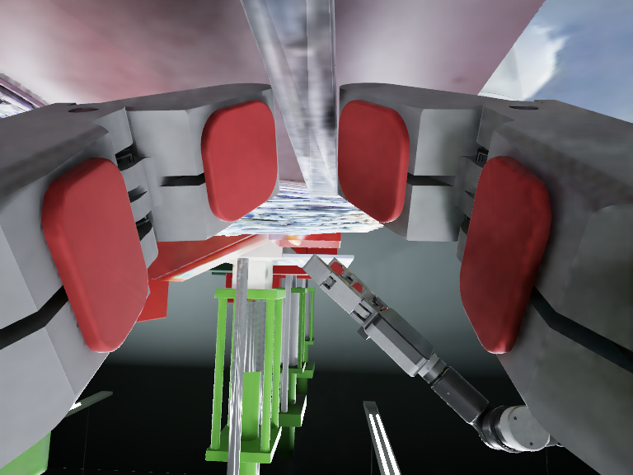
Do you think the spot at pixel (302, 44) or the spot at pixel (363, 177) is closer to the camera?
The spot at pixel (302, 44)
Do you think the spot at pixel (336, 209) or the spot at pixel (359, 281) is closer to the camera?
The spot at pixel (336, 209)
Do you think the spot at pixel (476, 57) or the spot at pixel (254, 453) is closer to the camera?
The spot at pixel (476, 57)
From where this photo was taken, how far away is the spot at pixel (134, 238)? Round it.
7 cm
